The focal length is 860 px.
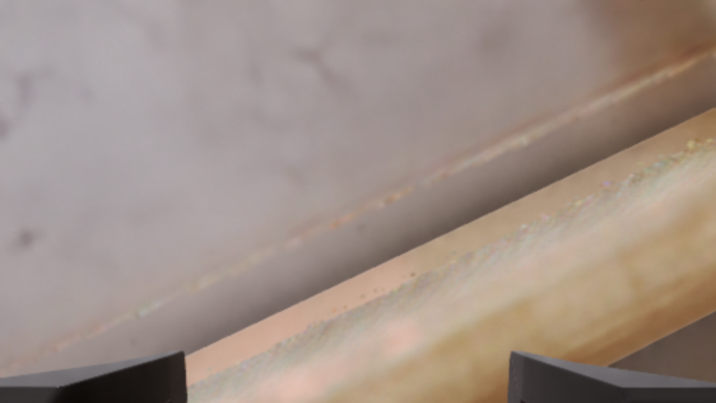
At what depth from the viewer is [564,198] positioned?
0.311 meters

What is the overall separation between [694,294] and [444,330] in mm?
89

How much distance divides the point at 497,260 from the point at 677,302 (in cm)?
6.4

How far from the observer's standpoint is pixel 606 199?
0.304m

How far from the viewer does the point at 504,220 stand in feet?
1.026

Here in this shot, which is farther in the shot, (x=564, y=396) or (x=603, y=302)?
(x=603, y=302)

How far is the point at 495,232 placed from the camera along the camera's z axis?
0.308m

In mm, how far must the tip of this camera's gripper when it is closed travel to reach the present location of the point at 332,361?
91

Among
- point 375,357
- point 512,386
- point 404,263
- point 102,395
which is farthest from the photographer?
point 404,263

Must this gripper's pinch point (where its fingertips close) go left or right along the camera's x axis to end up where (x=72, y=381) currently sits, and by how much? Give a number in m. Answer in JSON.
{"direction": "left", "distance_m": 0.042}

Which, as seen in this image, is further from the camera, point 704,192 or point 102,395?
point 704,192

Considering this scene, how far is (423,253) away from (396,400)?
55 millimetres

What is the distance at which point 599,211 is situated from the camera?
0.302 meters

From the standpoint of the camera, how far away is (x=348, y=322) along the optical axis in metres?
0.299

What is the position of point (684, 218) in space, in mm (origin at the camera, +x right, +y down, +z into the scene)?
(113, 6, 296)

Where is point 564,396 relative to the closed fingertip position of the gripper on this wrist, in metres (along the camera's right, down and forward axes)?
(0.040, -0.006, -0.048)

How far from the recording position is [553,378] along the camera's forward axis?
0.162 meters

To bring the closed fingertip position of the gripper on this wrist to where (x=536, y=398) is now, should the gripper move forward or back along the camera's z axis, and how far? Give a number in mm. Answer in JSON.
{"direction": "back", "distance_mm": 29}

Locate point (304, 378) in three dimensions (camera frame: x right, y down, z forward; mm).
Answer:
(-18, 60, 292)

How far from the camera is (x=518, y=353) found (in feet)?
0.631

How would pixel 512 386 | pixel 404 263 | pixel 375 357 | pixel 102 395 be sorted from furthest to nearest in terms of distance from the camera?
pixel 404 263, pixel 375 357, pixel 512 386, pixel 102 395

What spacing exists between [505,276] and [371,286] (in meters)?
0.048

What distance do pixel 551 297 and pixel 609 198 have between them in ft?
0.140

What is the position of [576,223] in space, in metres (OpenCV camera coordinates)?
(0.077, 0.008, 0.301)

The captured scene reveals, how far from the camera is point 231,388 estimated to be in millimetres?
295

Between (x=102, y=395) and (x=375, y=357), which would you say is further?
(x=375, y=357)

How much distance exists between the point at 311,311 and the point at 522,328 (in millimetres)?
75
